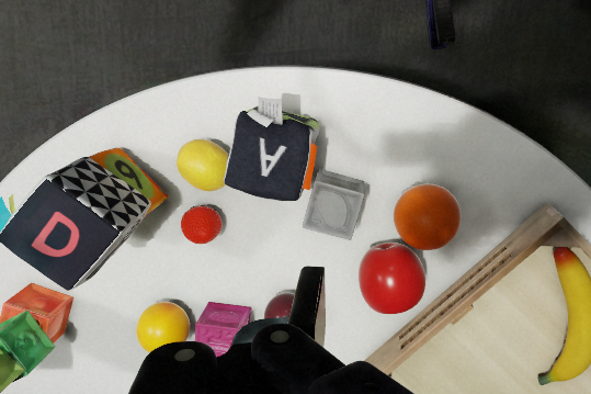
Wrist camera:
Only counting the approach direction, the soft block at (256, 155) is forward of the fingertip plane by 34.6 cm.
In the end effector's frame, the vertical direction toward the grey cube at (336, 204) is down.
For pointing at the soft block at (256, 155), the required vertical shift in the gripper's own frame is down.
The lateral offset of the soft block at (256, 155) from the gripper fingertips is 13.2 cm left.
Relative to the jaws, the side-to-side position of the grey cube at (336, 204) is 5.5 cm left.
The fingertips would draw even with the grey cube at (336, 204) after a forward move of 37.0 cm.
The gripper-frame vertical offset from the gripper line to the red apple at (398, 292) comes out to 18.7 cm down.
